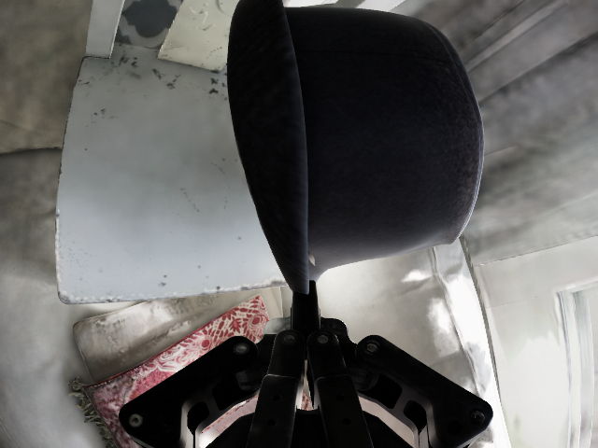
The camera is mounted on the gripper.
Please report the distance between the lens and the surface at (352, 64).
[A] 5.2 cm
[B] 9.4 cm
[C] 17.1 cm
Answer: [B]
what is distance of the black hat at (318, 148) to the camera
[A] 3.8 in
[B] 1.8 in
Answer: [A]
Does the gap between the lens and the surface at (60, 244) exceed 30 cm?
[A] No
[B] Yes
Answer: [A]
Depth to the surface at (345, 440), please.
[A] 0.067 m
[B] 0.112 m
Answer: [A]
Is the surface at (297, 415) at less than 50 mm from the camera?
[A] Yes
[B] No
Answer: [B]
